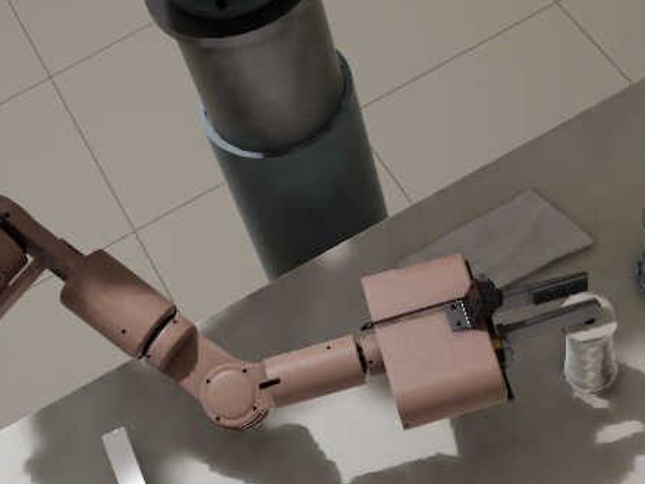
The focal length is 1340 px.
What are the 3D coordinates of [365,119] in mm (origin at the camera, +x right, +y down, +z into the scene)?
(80, -226, 2494)

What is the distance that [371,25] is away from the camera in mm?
2615

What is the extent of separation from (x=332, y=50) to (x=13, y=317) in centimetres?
117.6

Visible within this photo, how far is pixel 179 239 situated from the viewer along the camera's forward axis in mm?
2425

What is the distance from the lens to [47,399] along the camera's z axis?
2294 millimetres

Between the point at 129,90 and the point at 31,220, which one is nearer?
the point at 31,220

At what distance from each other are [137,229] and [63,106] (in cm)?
36.1

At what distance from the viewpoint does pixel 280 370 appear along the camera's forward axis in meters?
1.198

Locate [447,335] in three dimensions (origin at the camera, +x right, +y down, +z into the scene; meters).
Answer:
(0.110, 0.082, 1.185)

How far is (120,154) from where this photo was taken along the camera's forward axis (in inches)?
100.78

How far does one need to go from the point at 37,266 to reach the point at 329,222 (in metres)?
0.416

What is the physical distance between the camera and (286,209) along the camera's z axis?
1.537 meters

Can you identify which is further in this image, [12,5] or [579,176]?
[12,5]

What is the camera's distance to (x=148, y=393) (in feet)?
4.604

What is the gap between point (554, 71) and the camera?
8.110ft

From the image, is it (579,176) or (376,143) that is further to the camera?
(376,143)

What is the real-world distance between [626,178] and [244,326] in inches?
17.09

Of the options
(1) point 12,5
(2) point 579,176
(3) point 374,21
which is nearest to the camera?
(2) point 579,176

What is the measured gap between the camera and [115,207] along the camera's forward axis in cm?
249.3

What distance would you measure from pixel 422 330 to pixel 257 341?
0.274 meters

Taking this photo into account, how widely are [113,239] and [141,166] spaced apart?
0.544 feet

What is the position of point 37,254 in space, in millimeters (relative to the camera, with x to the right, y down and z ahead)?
(-274, 12, 1282)

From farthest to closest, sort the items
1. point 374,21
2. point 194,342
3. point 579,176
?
1. point 374,21
2. point 579,176
3. point 194,342
